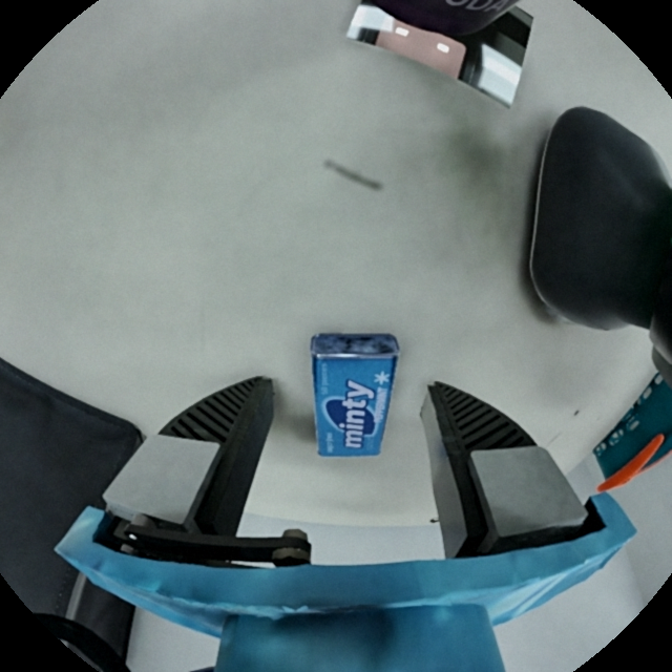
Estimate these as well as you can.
Of the spot at pixel <312, 399> and the blue box at <366, 387>, the more remote from the camera is the spot at pixel <312, 399>.
The distance from the camera to the spot at pixel <389, 555> minus the distance to the spot at pixel <228, 315> comes out to 12 centimetres.
From where the picture was taken, the spot at pixel <139, 474> is about 7 centimetres away.
The distance between the camera and the spot at pixel <447, 369> comes out to 15 centimetres.
In this image, the depth of the spot at pixel <253, 473> is roughly 10 centimetres.
